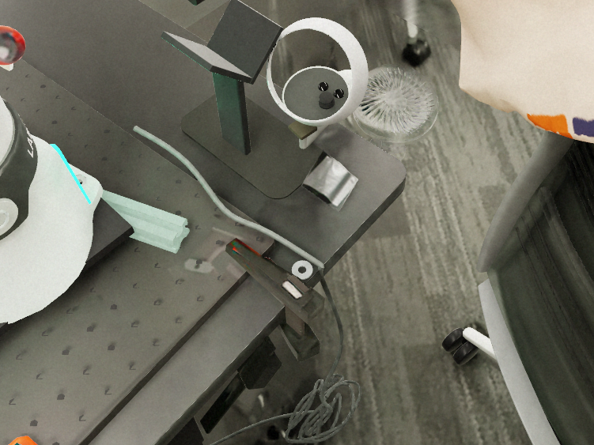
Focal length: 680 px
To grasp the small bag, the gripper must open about 0.050 m.
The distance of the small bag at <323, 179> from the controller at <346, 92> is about 0.091 m.
